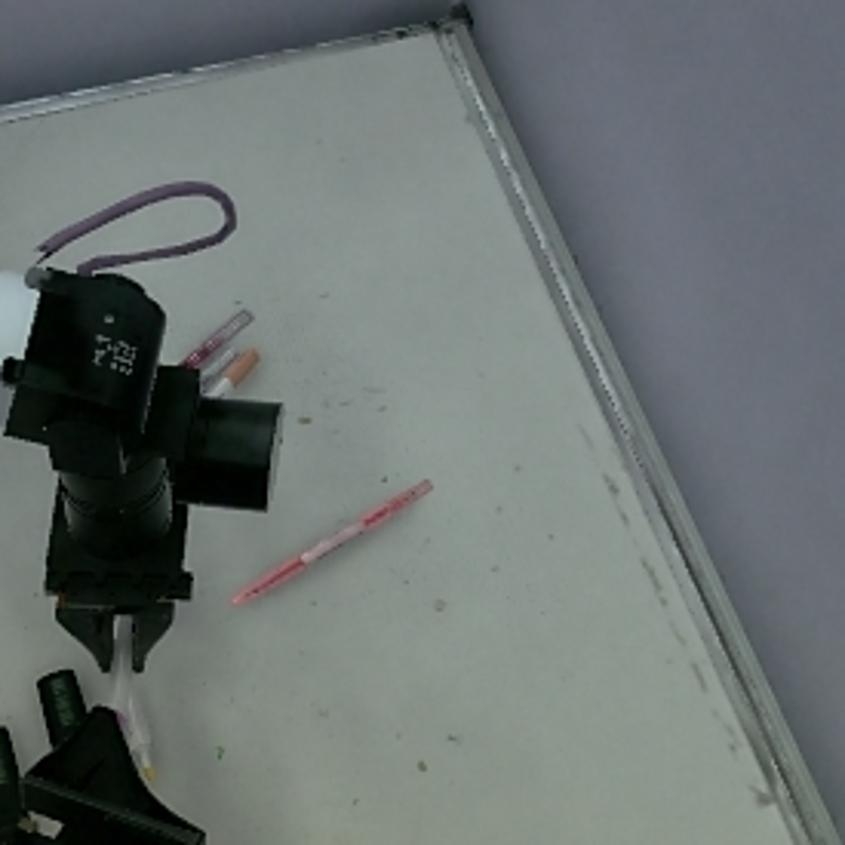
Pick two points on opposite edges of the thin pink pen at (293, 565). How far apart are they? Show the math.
True size: about 12.4 cm
Edges: (231, 603), (389, 508)
Apparent size = sqrt((389 - 231)^2 + (603 - 508)^2) = 184 px
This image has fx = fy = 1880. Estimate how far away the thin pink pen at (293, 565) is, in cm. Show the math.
Depth = focal length * true size / apparent size = 1880 * 12.4 / 184 = 126.7 cm
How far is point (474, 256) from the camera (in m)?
1.408
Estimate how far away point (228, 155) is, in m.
1.435
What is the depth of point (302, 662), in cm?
121.4
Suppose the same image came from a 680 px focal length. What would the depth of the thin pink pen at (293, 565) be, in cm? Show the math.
Depth = focal length * true size / apparent size = 680 * 12.4 / 184 = 45.8 cm
